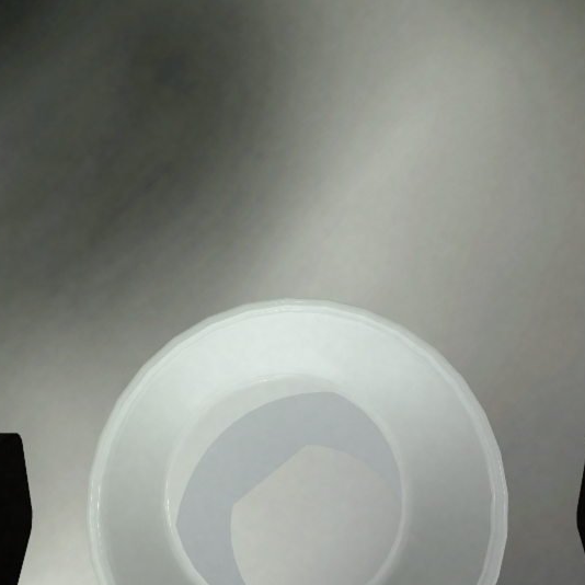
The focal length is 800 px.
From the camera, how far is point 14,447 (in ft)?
0.324

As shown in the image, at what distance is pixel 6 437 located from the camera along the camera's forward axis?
0.097m

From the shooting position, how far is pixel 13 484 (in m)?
0.098

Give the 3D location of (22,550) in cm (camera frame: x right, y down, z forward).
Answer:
(-3.4, 3.2, 10.2)

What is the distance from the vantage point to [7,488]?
3.79 inches

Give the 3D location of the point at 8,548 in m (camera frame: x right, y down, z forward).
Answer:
(-0.034, 0.031, 0.097)

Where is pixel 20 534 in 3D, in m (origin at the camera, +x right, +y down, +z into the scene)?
(-0.034, 0.030, 0.101)

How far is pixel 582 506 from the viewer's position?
4.11 inches

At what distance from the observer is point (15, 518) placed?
0.099m

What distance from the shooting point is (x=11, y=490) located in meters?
0.098

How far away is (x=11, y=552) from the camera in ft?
0.320

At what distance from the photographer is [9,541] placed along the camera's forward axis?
0.318 ft
